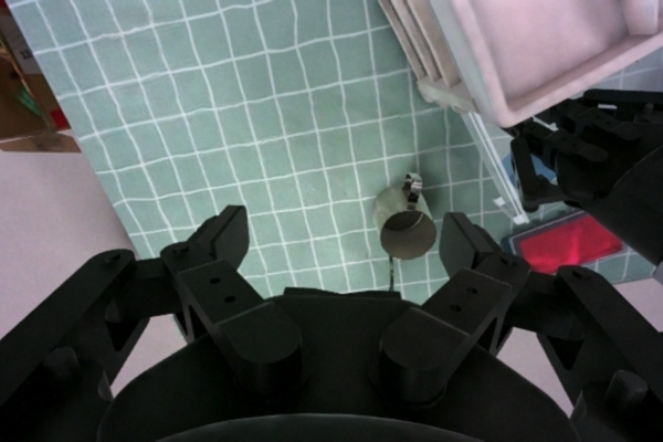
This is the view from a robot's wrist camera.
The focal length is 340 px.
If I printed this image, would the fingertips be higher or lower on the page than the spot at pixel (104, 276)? Higher
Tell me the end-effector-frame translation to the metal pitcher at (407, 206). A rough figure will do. Right: 0.07 m / down: 0.07 m / forward: 0.21 m
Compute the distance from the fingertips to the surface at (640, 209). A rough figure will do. Around 0.19 m
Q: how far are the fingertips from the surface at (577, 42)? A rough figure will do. Around 0.18 m
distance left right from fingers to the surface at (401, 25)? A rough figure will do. Right: 0.06 m
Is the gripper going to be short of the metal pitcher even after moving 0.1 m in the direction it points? Yes
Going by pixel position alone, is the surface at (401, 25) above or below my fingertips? Above
